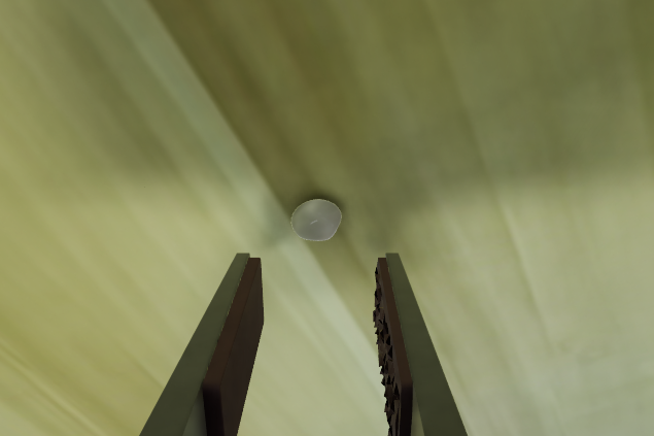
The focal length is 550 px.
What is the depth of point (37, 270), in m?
0.181
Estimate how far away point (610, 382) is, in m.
0.213
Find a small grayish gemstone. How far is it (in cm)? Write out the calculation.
Position in the image: (313, 213)
Endpoints: (291, 220), (340, 220)
Size in pixels = 340 - 291 = 49 px
Actual size ≈ 1.4 cm
Distance = focal length · actual size / size in pixels = 550 · 1.4 / 49 = 15.7 cm
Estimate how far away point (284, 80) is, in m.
0.143
